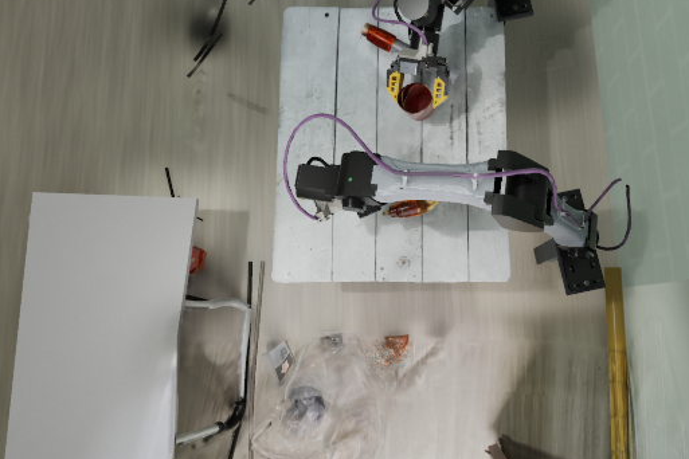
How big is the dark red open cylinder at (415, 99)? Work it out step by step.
True span ≈ 8.2 cm
Edges: (403, 87), (430, 114)
Span in pixels = √((430 - 403)² + (114 - 87)²) = 38 px
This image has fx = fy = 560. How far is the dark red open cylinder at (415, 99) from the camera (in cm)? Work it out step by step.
Distance from the camera = focal length × true span / span in pixels = 560 × 8.2 / 38 = 120.8 cm
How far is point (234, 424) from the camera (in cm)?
133.2
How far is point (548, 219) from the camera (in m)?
0.821
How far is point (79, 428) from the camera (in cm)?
113.9
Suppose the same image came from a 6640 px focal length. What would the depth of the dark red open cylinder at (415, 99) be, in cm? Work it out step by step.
Distance from the camera = focal length × true span / span in pixels = 6640 × 8.2 / 38 = 1432.8 cm
